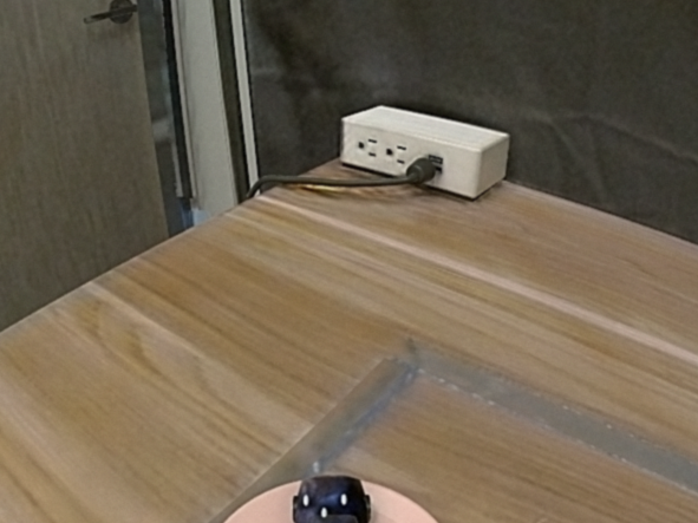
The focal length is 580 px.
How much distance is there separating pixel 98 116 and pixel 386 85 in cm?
131.2

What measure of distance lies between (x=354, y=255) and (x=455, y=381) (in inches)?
5.43

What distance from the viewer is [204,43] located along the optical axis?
169.3 cm

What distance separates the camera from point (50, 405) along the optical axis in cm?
26.5

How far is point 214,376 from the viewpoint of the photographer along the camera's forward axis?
29.0cm

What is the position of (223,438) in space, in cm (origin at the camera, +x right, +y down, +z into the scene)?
(-5.8, 8.1, 25.2)

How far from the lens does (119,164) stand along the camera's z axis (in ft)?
5.60

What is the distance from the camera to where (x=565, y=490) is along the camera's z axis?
0.23m

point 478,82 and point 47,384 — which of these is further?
point 478,82

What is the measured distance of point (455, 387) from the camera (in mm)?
284

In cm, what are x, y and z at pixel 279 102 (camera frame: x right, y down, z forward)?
(-7.6, -17.8, 62.3)

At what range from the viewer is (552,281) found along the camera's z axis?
374 millimetres

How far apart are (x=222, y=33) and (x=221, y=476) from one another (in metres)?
0.49

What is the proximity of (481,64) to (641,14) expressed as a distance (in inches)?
6.07

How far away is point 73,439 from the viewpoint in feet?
0.81
